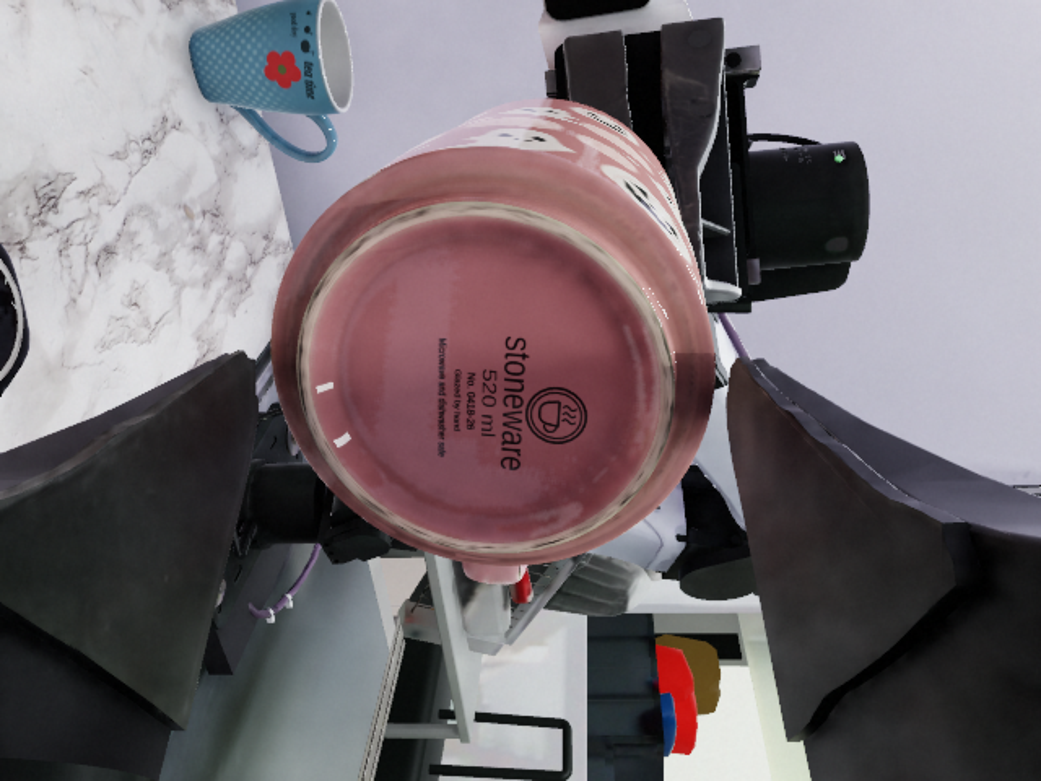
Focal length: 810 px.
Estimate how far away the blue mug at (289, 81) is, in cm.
61.7
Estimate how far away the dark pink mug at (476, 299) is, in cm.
15.8
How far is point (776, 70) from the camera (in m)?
0.732
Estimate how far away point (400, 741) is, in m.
1.690
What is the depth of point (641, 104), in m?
0.300
